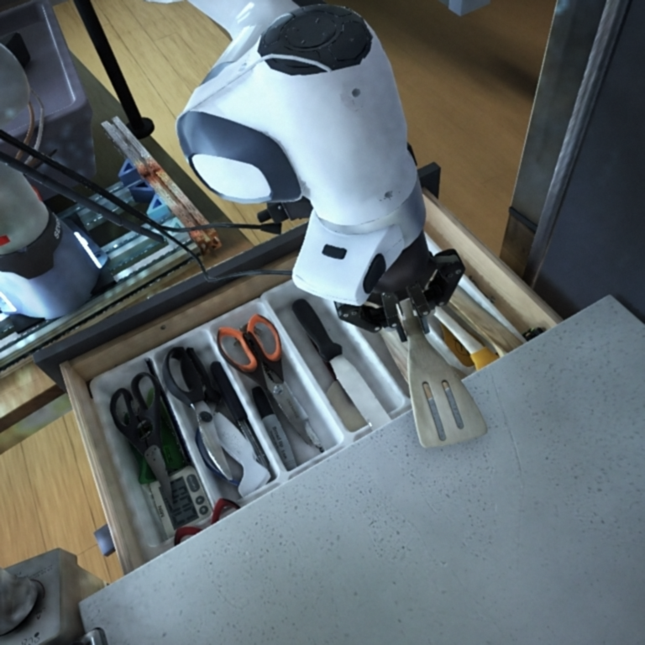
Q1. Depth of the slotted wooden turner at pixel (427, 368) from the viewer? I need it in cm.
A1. 58.3 centimetres

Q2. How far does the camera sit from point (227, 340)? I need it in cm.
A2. 87.4 centimetres

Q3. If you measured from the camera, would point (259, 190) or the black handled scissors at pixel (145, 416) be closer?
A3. Point (259, 190)

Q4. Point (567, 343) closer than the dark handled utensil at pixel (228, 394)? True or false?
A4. True

